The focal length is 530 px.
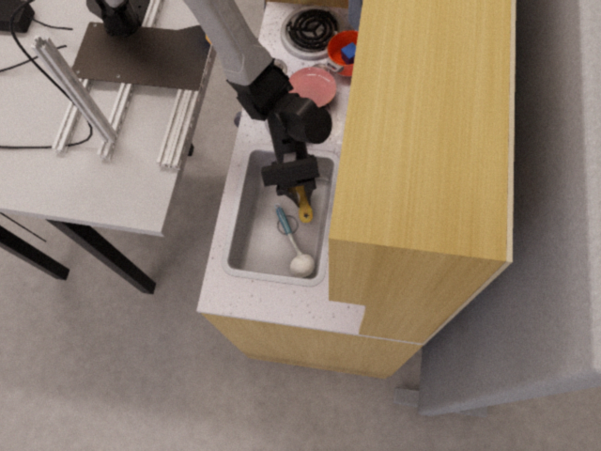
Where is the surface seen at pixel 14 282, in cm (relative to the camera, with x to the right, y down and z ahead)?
(-85.1, 16.9, 159.4)

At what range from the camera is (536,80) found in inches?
28.31

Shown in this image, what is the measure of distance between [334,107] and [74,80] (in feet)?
1.559

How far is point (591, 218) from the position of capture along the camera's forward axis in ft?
1.648

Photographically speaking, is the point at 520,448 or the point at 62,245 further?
the point at 62,245

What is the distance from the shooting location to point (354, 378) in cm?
144.4

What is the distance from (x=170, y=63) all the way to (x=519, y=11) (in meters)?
0.619

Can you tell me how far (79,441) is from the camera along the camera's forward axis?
142.1cm

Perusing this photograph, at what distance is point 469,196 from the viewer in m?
0.481

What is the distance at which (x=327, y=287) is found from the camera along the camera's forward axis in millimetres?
919

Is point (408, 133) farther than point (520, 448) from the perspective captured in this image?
No

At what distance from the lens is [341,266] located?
0.546m

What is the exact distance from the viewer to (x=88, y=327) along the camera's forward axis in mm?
1532

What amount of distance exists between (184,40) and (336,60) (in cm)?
30.3

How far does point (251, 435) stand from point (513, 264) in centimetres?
94.5

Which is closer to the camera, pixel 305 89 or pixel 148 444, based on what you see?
pixel 305 89

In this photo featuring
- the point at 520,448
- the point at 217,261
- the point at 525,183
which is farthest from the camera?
the point at 520,448

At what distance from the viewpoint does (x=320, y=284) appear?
922 millimetres

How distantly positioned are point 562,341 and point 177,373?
3.801 feet

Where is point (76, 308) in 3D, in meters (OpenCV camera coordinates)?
(-0.651, 0.242, 1.554)

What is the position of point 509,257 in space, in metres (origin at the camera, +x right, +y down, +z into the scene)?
(0.181, 0.028, 0.459)

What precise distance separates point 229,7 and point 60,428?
1.222m

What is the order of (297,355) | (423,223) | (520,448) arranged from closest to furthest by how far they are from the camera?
(423,223) < (297,355) < (520,448)
